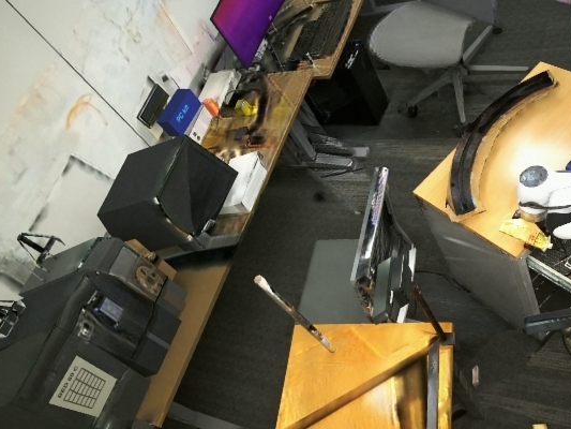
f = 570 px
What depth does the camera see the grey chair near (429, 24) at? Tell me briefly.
Roughly 3.13 meters.
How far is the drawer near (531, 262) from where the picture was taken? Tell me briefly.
The drawer near (531, 262) sits about 1.81 meters away.
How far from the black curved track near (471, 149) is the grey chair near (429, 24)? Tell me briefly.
That's roughly 1.44 meters.
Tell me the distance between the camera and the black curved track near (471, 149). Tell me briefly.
1.96 meters from the camera.
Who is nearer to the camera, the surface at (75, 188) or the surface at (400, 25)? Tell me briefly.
Looks like the surface at (75, 188).
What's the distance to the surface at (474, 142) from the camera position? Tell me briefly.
1.97 meters from the camera.
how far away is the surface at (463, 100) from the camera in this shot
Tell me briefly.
It's 3.26 meters away.
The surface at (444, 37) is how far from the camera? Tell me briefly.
The depth is 3.02 meters.
